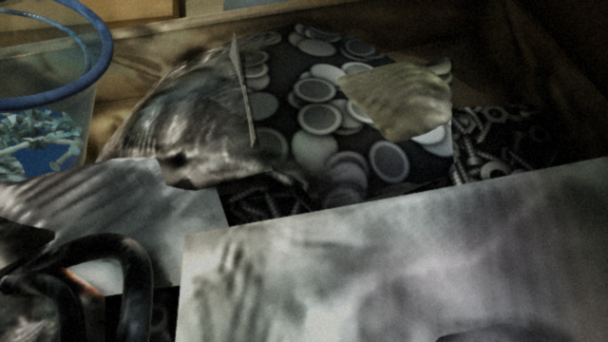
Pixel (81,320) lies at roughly fifteen centimetres from the camera.
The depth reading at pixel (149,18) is twenty-seven centimetres.
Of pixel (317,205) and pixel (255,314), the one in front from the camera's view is pixel (255,314).
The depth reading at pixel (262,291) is fifteen centimetres.
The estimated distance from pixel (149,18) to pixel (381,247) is nineteen centimetres.
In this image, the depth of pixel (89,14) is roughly twenty centimetres.
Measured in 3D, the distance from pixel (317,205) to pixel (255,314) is five centimetres.
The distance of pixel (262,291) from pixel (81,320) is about five centimetres.
